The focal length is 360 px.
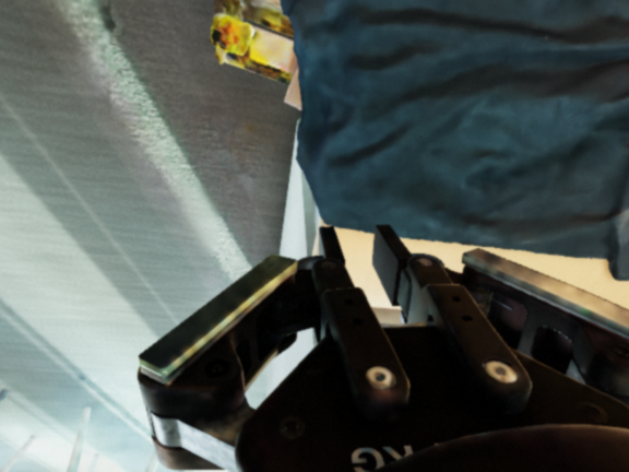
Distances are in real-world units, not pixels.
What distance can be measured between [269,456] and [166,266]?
1257 millimetres

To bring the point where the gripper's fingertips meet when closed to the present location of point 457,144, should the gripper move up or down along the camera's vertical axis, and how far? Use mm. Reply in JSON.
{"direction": "up", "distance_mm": 71}

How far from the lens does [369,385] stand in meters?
0.072

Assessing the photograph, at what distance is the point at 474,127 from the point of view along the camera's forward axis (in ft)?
0.836

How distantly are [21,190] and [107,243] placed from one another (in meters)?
0.271

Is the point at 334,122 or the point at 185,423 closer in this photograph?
the point at 185,423

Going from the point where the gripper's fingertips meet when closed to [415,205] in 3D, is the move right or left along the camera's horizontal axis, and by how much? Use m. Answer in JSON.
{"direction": "right", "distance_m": 0.062}

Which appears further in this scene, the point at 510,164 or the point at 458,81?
the point at 510,164

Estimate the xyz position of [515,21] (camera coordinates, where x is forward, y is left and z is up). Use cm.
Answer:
(22.1, -12.3, 13.2)

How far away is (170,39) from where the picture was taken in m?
0.849

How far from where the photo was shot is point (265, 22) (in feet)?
1.990

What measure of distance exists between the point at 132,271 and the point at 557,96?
127.4cm

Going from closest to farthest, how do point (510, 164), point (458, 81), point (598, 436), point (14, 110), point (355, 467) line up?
point (598, 436) → point (355, 467) → point (458, 81) → point (510, 164) → point (14, 110)

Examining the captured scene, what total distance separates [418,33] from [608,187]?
20.5 cm

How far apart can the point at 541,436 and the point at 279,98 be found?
985mm

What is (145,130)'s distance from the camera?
37.86 inches

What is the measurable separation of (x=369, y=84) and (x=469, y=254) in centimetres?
15.2

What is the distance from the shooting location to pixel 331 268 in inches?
4.94

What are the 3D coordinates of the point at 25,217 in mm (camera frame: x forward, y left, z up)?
(1082, 891, 56)

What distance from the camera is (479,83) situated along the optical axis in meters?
0.239

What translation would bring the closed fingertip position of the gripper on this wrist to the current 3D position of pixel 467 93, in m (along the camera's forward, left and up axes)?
(0.067, -0.084, 0.100)

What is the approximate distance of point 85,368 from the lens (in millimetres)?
1481

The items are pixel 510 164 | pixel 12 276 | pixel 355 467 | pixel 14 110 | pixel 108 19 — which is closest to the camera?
pixel 355 467

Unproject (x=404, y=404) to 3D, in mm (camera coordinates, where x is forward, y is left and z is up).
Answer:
(71, -18, -33)

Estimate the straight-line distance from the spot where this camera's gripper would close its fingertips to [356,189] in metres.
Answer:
0.111

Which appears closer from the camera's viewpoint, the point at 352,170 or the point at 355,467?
the point at 355,467

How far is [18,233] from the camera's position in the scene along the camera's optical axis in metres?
1.109
